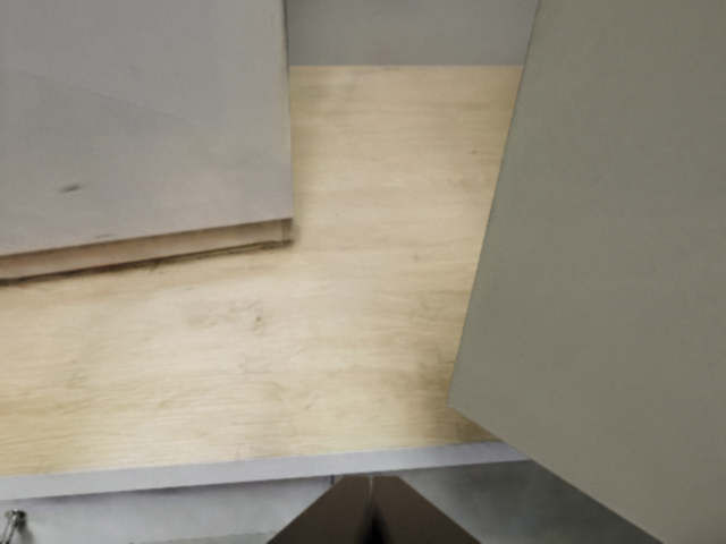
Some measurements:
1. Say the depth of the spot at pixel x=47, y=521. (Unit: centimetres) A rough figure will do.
The distance from the camera to the spot at pixel x=47, y=521 is 45 centimetres.
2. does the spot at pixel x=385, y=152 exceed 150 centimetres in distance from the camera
Nope
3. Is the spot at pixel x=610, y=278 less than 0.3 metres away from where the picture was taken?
Yep
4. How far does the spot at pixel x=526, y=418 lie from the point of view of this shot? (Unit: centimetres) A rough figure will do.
The z-distance from the camera to the spot at pixel x=526, y=418 is 24 centimetres.
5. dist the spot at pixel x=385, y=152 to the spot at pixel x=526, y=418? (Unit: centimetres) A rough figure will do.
The segment joining the spot at pixel x=385, y=152 and the spot at pixel x=526, y=418 has a length of 49 centimetres.
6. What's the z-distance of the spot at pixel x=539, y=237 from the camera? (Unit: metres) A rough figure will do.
The z-distance from the camera to the spot at pixel x=539, y=237 is 0.19 metres.
